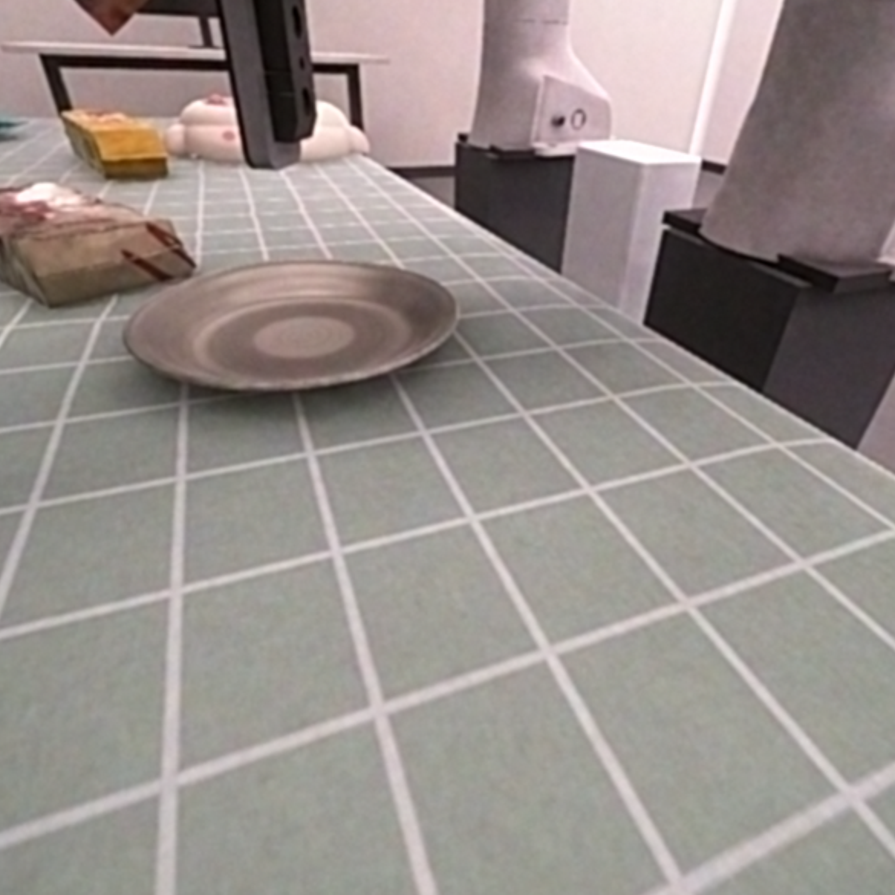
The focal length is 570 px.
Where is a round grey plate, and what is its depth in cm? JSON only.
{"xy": [303, 320], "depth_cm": 27.4}
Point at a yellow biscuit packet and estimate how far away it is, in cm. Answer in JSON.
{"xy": [91, 139], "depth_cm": 51.2}
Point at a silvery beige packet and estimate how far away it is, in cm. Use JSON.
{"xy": [112, 247], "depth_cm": 28.5}
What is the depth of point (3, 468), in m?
0.176
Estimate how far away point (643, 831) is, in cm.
10.0
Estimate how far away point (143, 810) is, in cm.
10.0
